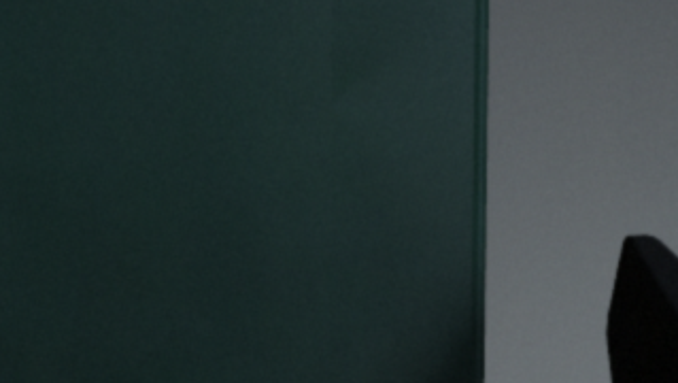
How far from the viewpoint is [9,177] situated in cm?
15.3

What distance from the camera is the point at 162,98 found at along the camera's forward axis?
15.3 cm

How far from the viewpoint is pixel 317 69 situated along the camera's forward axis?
15.3 centimetres

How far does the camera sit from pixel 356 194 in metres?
0.15

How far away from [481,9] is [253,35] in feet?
0.09

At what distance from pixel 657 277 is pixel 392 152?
0.04 meters

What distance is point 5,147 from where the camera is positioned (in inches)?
6.02

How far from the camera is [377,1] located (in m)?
0.15

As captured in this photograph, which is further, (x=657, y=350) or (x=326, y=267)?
(x=326, y=267)

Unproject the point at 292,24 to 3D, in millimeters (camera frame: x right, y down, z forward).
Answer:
(-5, -19, 152)

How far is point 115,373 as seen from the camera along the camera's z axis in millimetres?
155

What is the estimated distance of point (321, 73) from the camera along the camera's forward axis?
0.501ft

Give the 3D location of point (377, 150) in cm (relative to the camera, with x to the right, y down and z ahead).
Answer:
(0.4, -0.5, 15.3)

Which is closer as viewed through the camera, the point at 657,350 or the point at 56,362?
the point at 657,350

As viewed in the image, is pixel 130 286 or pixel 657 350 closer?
pixel 657 350

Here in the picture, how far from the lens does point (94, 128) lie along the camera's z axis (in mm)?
153

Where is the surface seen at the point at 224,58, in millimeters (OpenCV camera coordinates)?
(-13, -15, 152)

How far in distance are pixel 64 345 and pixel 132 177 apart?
0.02m
